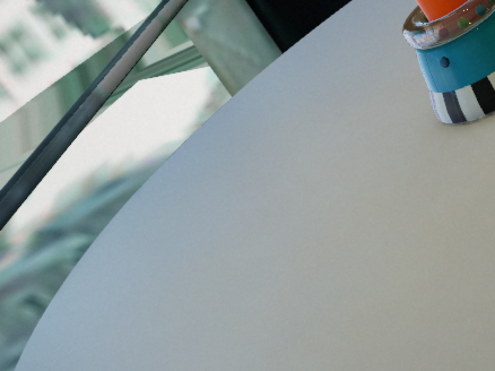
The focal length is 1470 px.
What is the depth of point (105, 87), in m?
2.322
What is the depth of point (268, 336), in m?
0.912
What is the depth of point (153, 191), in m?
1.305
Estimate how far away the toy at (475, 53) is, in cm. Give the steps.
Physical size: about 3.3 cm
Edge pixels: (464, 32), (487, 75)
Size in the image = sqrt((487 - 464)^2 + (75 - 32)^2) = 49 px
Depth = focal length * physical size / size in the image = 1470 * 3.3 / 49 = 99.0 cm
